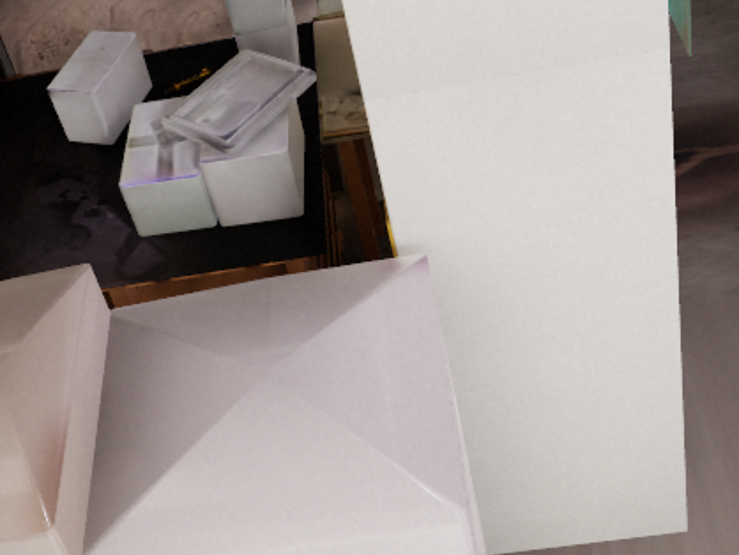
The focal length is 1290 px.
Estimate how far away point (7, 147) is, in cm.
377.1
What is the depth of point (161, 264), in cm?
322.6
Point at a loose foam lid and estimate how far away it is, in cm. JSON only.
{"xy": [264, 80], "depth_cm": 332.0}
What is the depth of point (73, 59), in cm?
369.9
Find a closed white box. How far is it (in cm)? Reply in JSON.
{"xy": [92, 71], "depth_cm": 362.6}
